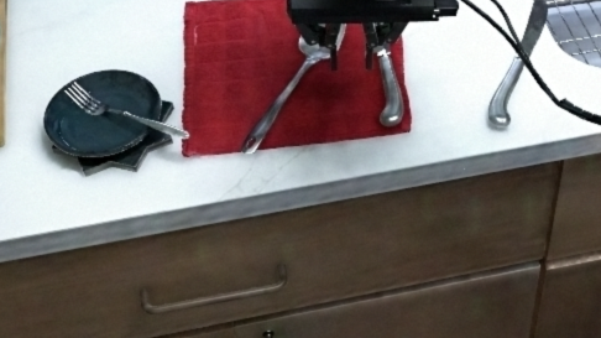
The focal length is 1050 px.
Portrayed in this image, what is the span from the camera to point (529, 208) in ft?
4.08

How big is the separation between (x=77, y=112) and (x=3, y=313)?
0.24m

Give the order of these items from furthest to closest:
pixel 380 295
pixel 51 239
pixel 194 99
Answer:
1. pixel 380 295
2. pixel 194 99
3. pixel 51 239

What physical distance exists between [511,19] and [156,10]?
0.45 m

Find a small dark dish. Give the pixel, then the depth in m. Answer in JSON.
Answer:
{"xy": [58, 123], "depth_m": 1.184}

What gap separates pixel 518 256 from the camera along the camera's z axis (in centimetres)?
131.6

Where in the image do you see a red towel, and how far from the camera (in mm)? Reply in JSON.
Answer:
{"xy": [244, 46], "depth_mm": 1268}

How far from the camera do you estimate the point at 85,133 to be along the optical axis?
3.849 ft

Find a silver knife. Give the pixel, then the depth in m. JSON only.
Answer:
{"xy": [511, 76], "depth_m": 1.190}

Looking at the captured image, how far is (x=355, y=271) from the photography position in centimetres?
127.4

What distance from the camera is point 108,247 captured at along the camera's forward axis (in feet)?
3.79

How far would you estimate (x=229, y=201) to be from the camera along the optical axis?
1.12 m

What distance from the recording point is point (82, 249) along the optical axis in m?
1.15

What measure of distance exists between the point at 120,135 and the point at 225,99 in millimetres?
128

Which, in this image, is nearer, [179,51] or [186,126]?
[186,126]

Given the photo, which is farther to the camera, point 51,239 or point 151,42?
point 151,42

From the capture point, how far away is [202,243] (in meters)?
1.18

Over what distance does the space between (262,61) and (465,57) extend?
0.24m

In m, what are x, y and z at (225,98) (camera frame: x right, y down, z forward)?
(-0.086, -0.081, 1.212)

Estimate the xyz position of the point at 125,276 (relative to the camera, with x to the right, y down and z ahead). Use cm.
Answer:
(-19.8, 12.2, 119.8)
